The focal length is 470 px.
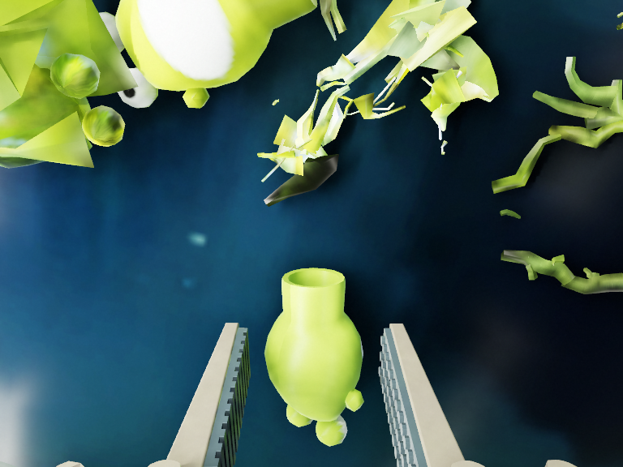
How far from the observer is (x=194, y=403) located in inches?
4.68

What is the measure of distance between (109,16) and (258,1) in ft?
0.13

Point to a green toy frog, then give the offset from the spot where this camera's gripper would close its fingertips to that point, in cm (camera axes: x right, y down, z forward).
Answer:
[328,342], offset (0.4, -0.5, -1.3)

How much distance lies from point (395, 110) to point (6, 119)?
0.10m

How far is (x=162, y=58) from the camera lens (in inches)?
4.36

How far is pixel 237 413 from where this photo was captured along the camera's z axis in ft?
0.42

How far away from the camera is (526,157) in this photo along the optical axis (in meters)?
0.14

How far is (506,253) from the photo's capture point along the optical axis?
157 mm

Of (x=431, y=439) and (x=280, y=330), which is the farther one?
(x=280, y=330)

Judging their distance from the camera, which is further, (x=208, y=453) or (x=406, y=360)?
(x=406, y=360)

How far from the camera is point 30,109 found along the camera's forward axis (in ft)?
0.37

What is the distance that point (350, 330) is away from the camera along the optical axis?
0.15 metres

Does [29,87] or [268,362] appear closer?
[29,87]

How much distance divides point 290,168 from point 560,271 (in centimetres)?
9.6

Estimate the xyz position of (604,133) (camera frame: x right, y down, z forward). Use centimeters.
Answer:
(8.6, -3.0, 13.9)

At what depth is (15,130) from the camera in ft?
0.37

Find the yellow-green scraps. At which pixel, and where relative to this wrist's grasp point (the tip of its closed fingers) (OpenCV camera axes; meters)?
[410,26], offset (0.025, -0.093, -0.031)

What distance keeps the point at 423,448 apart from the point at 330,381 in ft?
0.13

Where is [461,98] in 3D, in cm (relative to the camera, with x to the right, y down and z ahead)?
(4.2, -3.8, 13.2)
